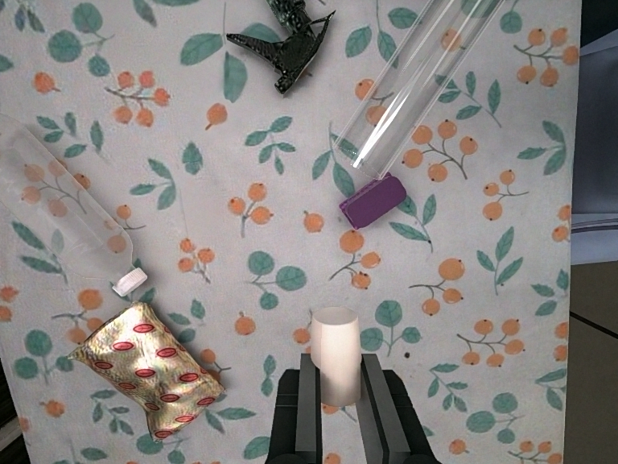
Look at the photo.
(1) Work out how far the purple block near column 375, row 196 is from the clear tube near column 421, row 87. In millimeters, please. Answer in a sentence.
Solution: A straight line from the purple block near column 375, row 196 to the clear tube near column 421, row 87 would be 204 millimeters long.
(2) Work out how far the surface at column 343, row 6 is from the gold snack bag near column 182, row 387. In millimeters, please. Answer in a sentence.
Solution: A straight line from the surface at column 343, row 6 to the gold snack bag near column 182, row 387 would be 445 millimeters long.
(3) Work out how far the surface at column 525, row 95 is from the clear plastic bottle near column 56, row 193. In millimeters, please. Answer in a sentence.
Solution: A straight line from the surface at column 525, row 95 to the clear plastic bottle near column 56, row 193 would be 490 millimeters long.
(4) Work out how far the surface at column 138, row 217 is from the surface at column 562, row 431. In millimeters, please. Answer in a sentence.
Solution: A straight line from the surface at column 138, row 217 to the surface at column 562, row 431 would be 593 millimeters long.
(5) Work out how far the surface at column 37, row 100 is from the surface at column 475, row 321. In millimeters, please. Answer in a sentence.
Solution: A straight line from the surface at column 37, row 100 to the surface at column 475, row 321 would be 557 millimeters long.
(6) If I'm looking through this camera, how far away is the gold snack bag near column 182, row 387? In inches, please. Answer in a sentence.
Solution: The distance from the camera to the gold snack bag near column 182, row 387 is 12.8 inches.
